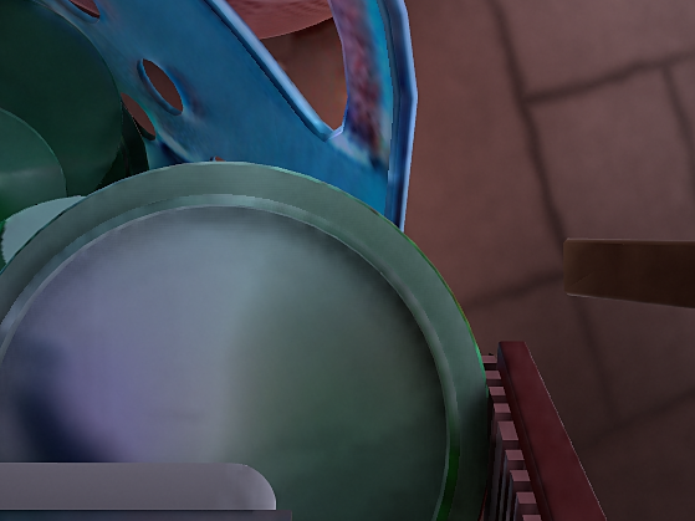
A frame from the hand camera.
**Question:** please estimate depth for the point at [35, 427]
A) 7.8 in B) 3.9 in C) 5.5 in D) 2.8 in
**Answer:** C)

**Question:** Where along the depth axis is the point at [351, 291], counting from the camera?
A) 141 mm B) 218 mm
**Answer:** A)

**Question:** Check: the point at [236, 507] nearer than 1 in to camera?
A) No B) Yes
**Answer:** A)

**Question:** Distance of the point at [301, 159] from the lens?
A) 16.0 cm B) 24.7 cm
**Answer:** B)

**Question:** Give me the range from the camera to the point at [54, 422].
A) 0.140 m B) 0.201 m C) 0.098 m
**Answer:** A)

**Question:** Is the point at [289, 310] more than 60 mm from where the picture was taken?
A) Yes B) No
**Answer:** A)

